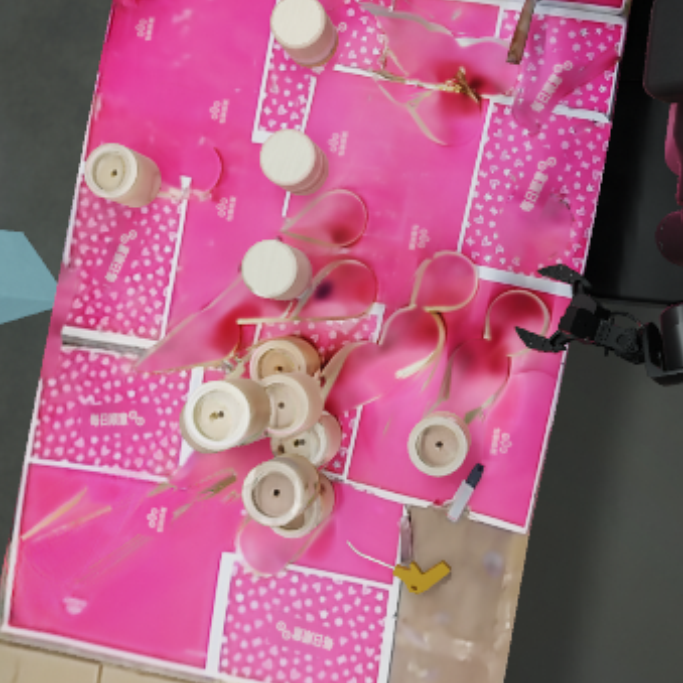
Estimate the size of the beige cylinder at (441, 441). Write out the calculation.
Real size ~ 13.9 cm
Opposite edges: (416, 467), (463, 420)
Size in pixels = sqrt((463 - 416)**2 + (467 - 420)**2) = 66 px
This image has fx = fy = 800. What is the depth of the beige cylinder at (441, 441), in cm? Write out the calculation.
Distance = focal length * real size / size in pixels = 800 * 13.9 / 66 = 168.5 cm
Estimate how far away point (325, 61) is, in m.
1.86
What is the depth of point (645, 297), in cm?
204.4
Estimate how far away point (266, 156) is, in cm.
173.9
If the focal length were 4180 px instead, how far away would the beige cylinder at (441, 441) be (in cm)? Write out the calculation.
Distance = focal length * real size / size in pixels = 4180 * 13.9 / 66 = 880.3 cm
